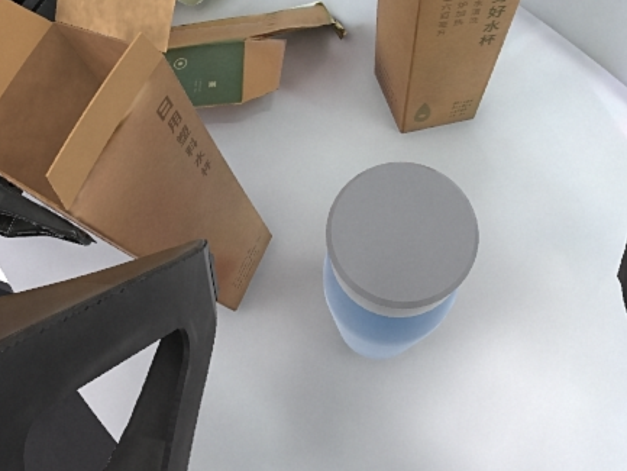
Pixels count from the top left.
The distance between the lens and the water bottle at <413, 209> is 13.7cm.
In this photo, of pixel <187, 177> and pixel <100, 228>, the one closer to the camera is pixel <100, 228>.
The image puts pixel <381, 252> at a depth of 13.4cm.
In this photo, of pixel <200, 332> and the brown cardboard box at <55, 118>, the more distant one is the brown cardboard box at <55, 118>.
